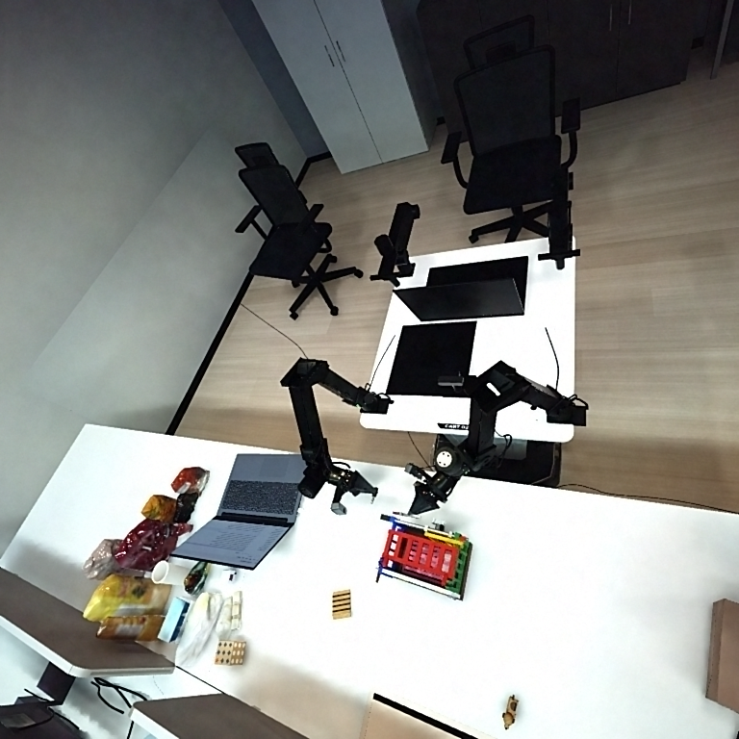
What's the physical length of the black panel located at (449, 289)? Answer in a sentence. From one end to the other, the black panel located at (449, 289) is roughly 1.5 feet.
Guess how far the mat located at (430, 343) is from the lens. Answer in a sentence. The mat appears at a camera distance of 4.9 feet.
What's the as-the-crow-flies distance from the white bag located at (195, 643) to the black panel located at (449, 289)? Answer in a sentence. In the real scene, the white bag located at (195, 643) and the black panel located at (449, 289) are separated by 4.3 feet, point to point.
